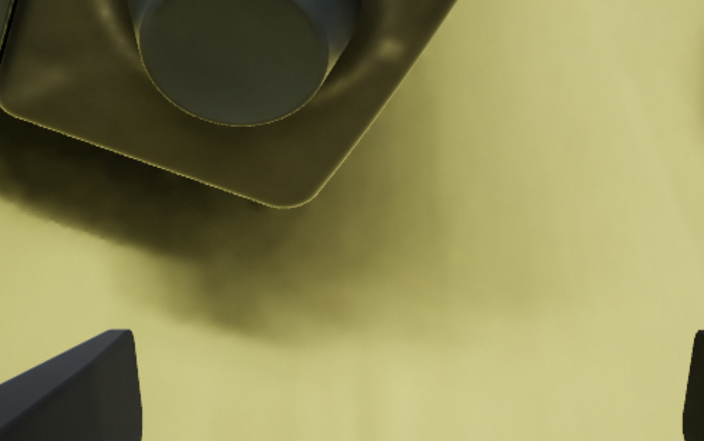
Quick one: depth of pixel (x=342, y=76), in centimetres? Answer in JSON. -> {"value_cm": 17.6}
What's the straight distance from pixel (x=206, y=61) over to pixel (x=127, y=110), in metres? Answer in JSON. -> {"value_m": 0.033}
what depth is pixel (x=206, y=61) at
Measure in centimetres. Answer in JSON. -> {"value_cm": 15.5}
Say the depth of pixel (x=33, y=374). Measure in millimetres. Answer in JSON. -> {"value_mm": 100}
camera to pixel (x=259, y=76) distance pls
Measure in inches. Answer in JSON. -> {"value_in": 6.2}
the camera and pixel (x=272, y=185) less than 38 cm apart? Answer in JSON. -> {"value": true}
